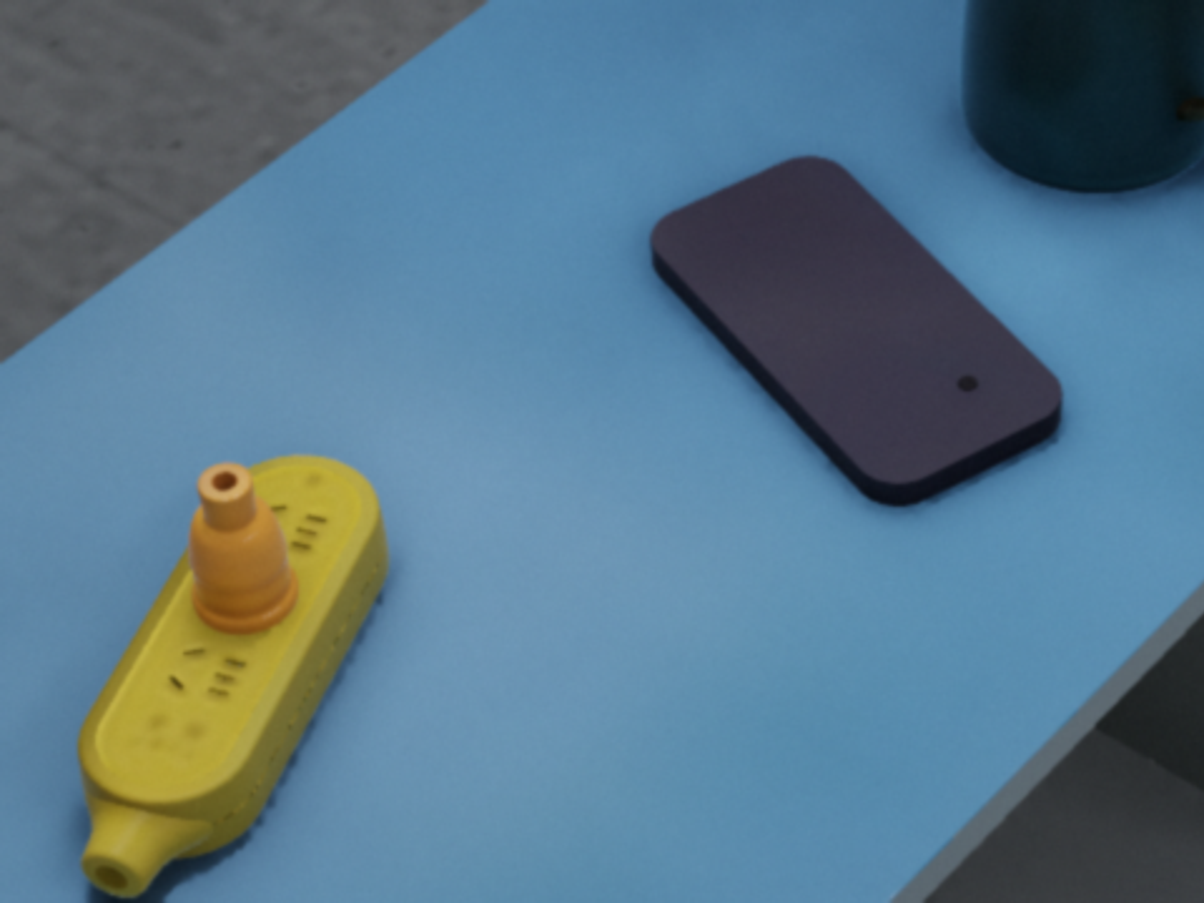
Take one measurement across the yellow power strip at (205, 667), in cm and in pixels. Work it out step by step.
Actual size ≈ 6.3 cm
Edge pixels: (138, 630), (308, 723)
Size in pixels = √((308 - 138)² + (723 - 630)²) = 194 px
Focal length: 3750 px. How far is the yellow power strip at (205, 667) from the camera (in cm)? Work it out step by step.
Depth = focal length · actual size / size in pixels = 3750 · 6.3 / 194 = 121.8 cm
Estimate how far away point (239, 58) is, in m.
2.808
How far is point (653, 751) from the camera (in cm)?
121.7
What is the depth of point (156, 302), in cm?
137.1
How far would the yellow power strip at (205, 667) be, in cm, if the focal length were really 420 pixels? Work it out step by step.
Depth = focal length · actual size / size in pixels = 420 · 6.3 / 194 = 13.6 cm
